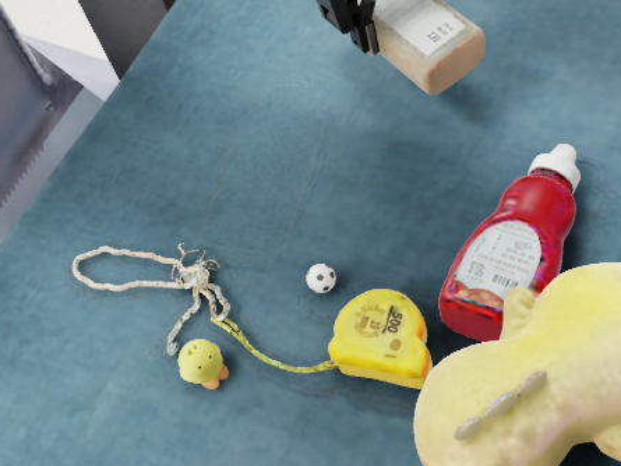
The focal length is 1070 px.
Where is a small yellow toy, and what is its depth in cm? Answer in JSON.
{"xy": [196, 360], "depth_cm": 80.9}
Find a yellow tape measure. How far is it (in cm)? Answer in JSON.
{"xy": [399, 339], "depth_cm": 78.4}
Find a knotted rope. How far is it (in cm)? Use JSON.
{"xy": [193, 269], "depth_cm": 86.6}
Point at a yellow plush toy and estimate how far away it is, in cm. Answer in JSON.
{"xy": [596, 334], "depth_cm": 68.9}
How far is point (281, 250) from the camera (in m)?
0.881
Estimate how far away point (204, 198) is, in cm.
91.8
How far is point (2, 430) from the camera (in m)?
0.843
